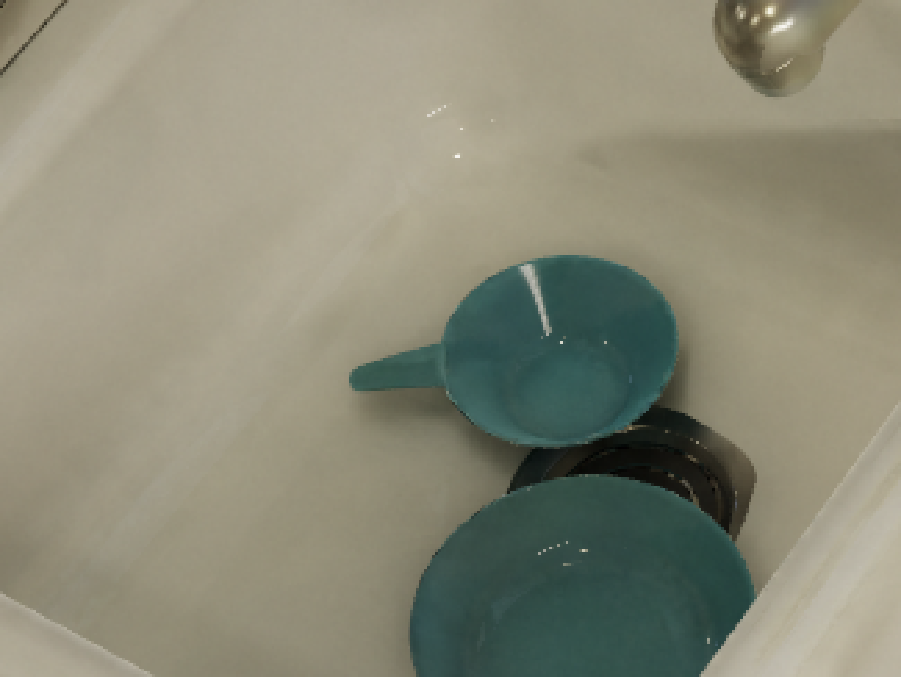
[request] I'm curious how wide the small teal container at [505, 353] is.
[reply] approximately 0.4 feet
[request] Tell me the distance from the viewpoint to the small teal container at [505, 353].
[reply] approximately 6.8 feet
